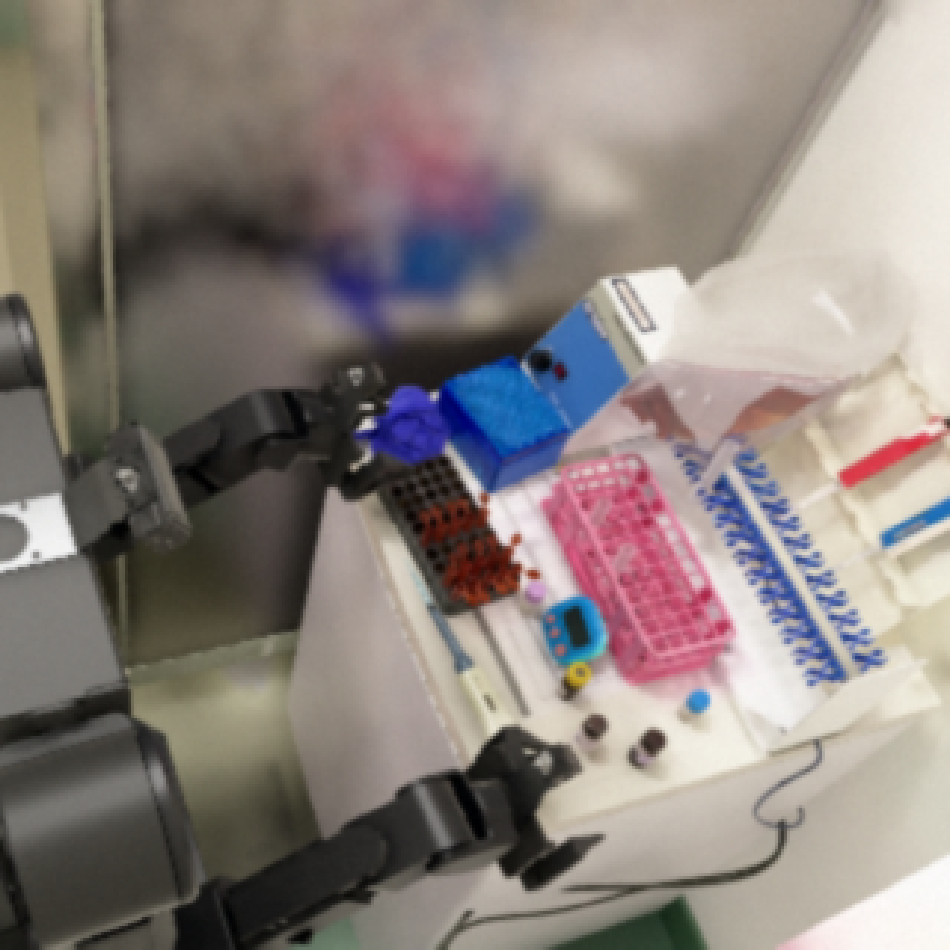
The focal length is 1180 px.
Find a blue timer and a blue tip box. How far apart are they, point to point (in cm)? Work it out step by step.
Blue timer: pixel (568, 630), depth ≈ 127.0 cm
Blue tip box: pixel (535, 461), depth ≈ 138.9 cm
Difference across the image ≈ 18.4 cm
Depth difference = 138.9 - 127.0 = 11.9 cm
Straight-line distance = √(difference across the image² + depth difference²) = √(18.4² + 11.9²) = 21.9 cm
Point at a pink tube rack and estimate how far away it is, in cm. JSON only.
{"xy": [621, 613], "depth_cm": 126.1}
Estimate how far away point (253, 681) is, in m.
2.220
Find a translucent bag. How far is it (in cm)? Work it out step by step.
Location: (770, 339)
Edges: (746, 255), (816, 394)
Size in the image = √((816 - 746)² + (394 - 255)²) = 156 px
Physical size ≈ 18.1 cm
Depth = focal length × physical size / size in the image = 1180 × 18.1 / 156 = 136.9 cm
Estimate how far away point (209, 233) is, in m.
1.209
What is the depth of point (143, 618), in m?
1.865
